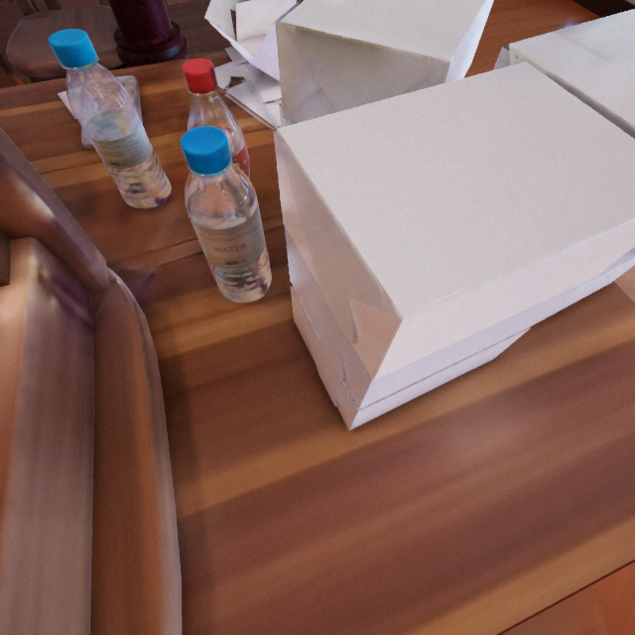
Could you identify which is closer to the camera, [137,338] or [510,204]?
[510,204]

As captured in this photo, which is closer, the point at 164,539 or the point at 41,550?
the point at 41,550

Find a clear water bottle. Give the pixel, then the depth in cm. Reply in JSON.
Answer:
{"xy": [230, 215], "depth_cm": 26.3}

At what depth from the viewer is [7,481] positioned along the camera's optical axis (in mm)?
180

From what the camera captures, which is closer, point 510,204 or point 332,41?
point 510,204

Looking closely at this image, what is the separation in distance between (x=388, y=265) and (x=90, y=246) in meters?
0.29

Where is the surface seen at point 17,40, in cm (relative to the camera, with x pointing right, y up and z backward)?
(-102.7, 94.9, -119.8)

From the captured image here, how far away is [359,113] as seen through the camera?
180 millimetres

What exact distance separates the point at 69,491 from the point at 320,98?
0.32 meters

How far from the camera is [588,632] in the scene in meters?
0.82

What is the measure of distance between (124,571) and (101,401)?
0.12 meters

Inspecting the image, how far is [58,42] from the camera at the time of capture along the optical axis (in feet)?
0.96

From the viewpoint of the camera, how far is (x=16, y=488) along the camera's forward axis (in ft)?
0.59

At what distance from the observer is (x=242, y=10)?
0.58 m

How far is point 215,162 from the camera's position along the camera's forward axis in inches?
9.29

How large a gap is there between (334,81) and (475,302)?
199 mm

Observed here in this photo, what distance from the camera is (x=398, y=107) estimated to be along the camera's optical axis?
18.3 cm

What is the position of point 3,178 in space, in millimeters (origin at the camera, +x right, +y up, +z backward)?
(-197, 87, -219)
